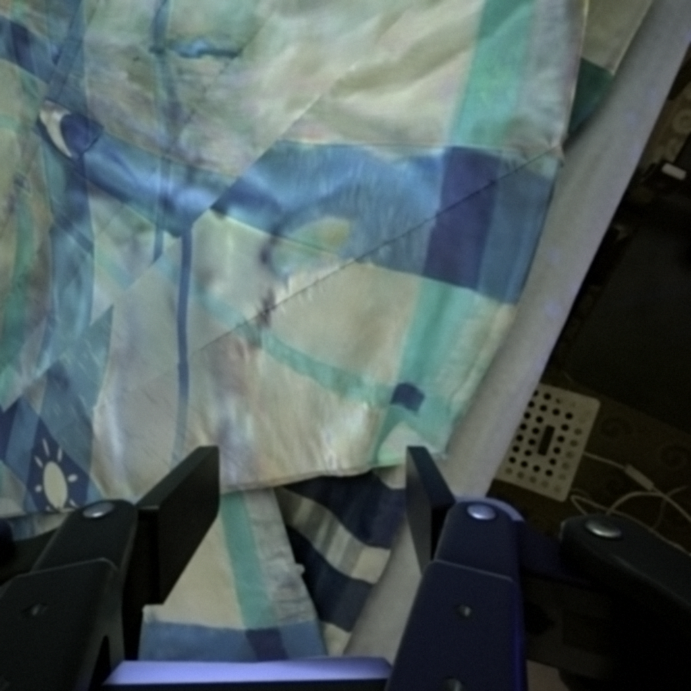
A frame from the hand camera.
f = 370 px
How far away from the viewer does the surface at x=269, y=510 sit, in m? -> 0.238 metres
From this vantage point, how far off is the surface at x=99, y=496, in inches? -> 11.0 inches
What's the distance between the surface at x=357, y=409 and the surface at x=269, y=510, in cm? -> 9.8 centimetres
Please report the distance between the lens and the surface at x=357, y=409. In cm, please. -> 20.0 centimetres
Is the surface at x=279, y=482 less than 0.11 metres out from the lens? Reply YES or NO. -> NO
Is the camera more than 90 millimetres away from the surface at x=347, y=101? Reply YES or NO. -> YES
